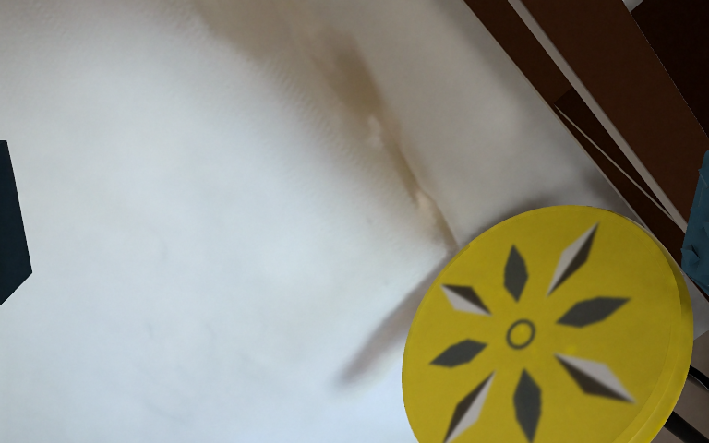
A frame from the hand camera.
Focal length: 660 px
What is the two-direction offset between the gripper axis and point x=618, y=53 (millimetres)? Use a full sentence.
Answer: To center point x=618, y=53 on the tool axis, the gripper moves 143 millimeters to the right and 16 millimeters down.
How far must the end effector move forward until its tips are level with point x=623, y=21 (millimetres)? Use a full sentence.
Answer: Along where the gripper points, the separation between its tips and point x=623, y=21 is 268 millimeters.
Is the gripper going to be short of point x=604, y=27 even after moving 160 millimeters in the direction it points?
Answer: Yes
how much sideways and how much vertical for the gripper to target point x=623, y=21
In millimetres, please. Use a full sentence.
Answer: To point right at point x=623, y=21, I need to shift 142 millimeters to the right and 1 millimeter up.
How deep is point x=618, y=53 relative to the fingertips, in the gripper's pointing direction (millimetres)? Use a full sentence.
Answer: In the pointing direction, the distance still to close between the jaws and point x=618, y=53 is 272 millimeters.
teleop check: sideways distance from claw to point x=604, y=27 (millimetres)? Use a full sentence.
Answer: The sideways correction needed to align the end effector with point x=604, y=27 is 131 millimeters to the right.
